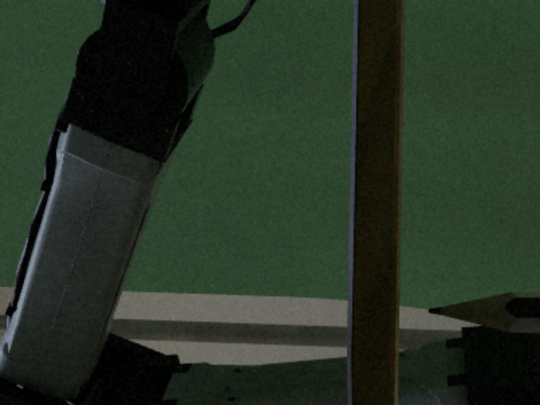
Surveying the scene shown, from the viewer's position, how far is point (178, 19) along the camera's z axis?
1.358 ft

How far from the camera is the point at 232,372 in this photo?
1.837 ft

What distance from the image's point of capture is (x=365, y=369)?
52 mm

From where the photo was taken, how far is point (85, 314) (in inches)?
20.05

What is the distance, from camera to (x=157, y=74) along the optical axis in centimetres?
42.3

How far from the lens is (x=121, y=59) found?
423 mm

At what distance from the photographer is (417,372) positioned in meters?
0.515

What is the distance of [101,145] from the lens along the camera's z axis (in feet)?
1.477

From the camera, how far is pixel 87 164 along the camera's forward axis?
0.458 metres
